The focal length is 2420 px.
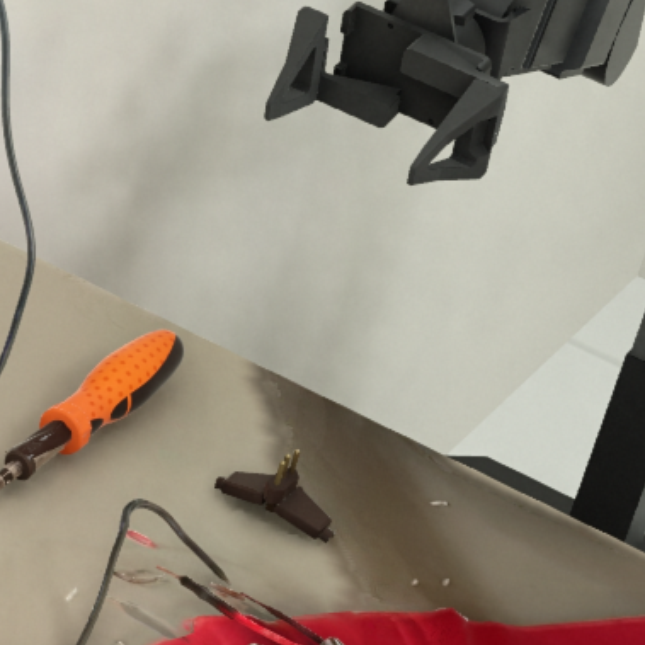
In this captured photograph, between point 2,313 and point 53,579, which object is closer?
point 53,579

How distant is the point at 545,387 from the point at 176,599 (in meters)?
1.912

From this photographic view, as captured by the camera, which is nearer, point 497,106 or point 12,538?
point 12,538

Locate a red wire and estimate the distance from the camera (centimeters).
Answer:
(198, 589), 113.4 centimeters

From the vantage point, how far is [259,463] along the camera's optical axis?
4.215 feet

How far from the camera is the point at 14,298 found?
1.370 m

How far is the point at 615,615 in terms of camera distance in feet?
4.079

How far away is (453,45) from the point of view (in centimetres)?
152.4

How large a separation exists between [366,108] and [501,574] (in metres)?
0.412

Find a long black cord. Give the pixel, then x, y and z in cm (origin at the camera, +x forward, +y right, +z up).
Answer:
[29, 247], at (113.1, -13.7, 3.5)

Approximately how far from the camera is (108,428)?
4.196 ft

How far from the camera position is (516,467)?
9.389 ft

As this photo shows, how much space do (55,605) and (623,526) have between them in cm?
89.4

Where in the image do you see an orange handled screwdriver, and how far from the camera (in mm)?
[94,397], 1254 mm

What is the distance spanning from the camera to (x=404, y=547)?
1.250 metres

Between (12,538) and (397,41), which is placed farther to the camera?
(397,41)

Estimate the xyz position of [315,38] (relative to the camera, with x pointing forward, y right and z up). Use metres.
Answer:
(1.522, -0.004, 0.179)

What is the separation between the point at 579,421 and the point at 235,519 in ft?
5.883

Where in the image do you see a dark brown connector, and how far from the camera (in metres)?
[293, 496], 1.239 metres

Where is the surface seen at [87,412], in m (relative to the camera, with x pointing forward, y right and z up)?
(1.244, -0.121, -0.046)

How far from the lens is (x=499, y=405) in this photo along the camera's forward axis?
2976mm
